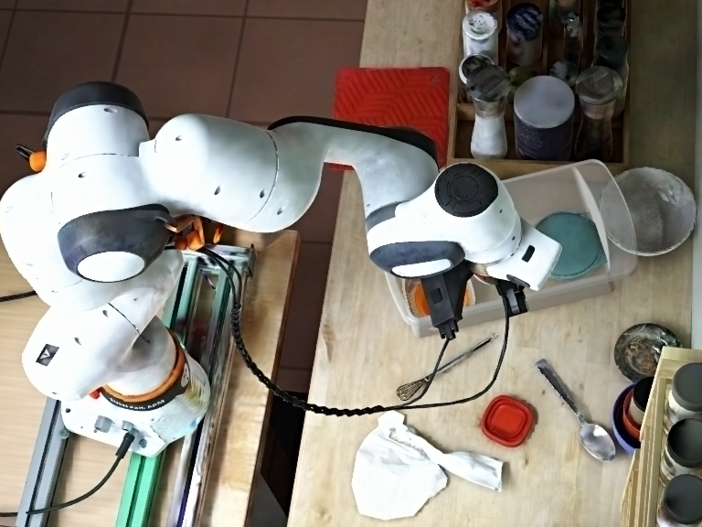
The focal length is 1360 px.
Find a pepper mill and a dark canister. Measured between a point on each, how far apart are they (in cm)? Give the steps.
Pepper mill: pixel (595, 135), depth ≈ 201.1 cm
Dark canister: pixel (547, 145), depth ≈ 201.2 cm
Difference in the image plane ≈ 7.1 cm
Depth difference = 201.2 - 201.1 = 0.1 cm
Total distance = sqrt(difference in the image plane^2 + depth difference^2) = sqrt(7.1^2 + 0.1^2) = 7.1 cm
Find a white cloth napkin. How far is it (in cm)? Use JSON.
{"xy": [400, 481], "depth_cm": 191.7}
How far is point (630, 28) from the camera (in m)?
2.127
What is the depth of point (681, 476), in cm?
114.8
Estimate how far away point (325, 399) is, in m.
1.989
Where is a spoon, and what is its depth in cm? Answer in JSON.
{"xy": [603, 446], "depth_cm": 189.6}
